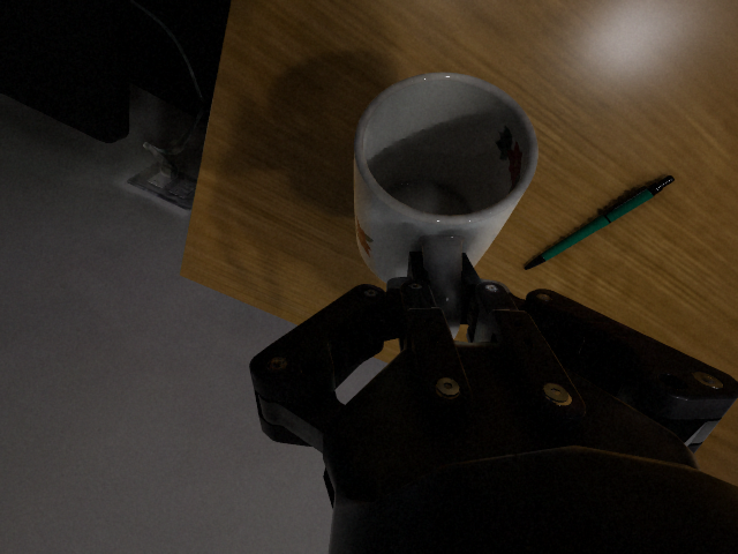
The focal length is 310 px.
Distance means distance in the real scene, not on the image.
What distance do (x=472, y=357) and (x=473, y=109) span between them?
0.146 metres

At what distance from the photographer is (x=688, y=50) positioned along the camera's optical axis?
8.69 inches

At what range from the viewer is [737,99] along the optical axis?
236mm

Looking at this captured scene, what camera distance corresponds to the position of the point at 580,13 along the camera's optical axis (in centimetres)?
21.4

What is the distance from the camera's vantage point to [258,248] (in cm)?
36.8

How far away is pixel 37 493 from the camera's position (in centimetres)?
33.4

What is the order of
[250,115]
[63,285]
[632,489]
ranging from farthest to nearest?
[63,285] → [250,115] → [632,489]

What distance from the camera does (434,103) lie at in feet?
0.588

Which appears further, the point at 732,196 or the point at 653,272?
the point at 653,272

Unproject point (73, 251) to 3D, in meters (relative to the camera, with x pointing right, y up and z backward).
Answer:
(-0.486, 0.043, -0.516)

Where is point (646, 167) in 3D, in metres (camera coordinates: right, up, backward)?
(0.240, 0.094, -0.272)

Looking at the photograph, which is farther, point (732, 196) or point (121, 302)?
point (121, 302)

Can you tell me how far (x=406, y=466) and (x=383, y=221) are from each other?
0.114 metres

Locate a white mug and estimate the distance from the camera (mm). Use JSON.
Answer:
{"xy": [413, 146], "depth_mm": 215}

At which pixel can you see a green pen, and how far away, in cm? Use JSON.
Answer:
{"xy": [647, 192], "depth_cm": 27.5}

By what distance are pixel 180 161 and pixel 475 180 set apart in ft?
2.682

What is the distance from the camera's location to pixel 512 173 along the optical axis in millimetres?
171

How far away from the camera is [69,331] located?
44.1 centimetres

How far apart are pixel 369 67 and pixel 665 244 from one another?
13.11 inches
